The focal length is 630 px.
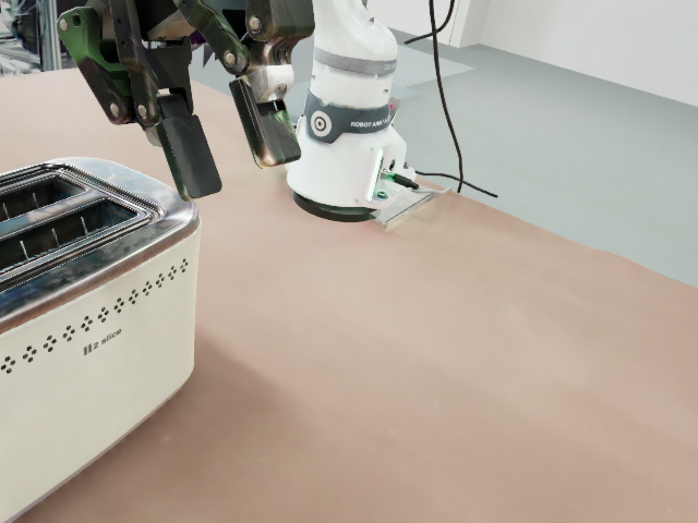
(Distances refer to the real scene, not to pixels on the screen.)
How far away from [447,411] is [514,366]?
0.116m

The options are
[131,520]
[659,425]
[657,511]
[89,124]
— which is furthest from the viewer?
[89,124]

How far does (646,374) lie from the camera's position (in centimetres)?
70.2

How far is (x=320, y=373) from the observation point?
61.6cm

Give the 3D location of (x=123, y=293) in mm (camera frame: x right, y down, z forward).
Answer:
(-151, 22, 422)

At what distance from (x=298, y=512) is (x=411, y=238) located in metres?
0.485

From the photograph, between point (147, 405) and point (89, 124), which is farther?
point (89, 124)

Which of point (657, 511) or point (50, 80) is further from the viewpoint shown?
point (50, 80)

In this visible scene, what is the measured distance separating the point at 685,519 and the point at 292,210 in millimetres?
595

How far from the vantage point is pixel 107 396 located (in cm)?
45.0

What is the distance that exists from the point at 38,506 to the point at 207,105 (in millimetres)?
915

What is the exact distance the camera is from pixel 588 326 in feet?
2.517

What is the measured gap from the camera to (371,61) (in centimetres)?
80.1

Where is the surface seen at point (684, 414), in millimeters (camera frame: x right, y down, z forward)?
(347, 159, 652)

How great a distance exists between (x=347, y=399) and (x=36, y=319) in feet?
1.000

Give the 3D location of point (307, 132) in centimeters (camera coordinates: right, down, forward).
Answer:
(-5.9, -18.0, 87.9)

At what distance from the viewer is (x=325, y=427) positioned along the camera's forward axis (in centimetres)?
55.6

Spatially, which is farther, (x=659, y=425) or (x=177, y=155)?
(x=659, y=425)

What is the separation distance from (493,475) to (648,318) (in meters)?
0.387

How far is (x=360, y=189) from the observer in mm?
888

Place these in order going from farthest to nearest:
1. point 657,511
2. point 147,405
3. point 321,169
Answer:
point 321,169 > point 657,511 > point 147,405

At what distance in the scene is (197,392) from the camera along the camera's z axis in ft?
1.861

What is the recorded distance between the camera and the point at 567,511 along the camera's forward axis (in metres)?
0.520
